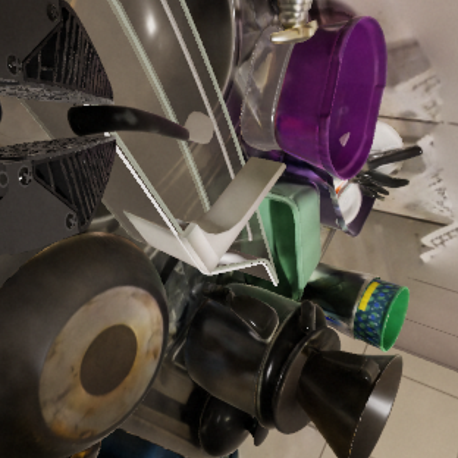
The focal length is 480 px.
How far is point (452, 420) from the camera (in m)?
1.461
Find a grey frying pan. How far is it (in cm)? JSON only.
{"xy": [55, 319], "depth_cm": 36.5}
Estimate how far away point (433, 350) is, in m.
1.477
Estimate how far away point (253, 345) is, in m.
0.539
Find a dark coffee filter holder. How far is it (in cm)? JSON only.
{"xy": [332, 398], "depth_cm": 50.1}
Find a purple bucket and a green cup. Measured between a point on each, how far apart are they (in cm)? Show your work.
Purple bucket: at (345, 59), depth ≈ 62.6 cm
Green cup: at (376, 326), depth ≈ 62.7 cm
Difference in the image plane ≈ 35.4 cm
Depth difference = 62.7 − 62.6 = 0.1 cm
Distance = √(difference in the image plane² + depth difference²) = √(35.4² + 0.1²) = 35.4 cm
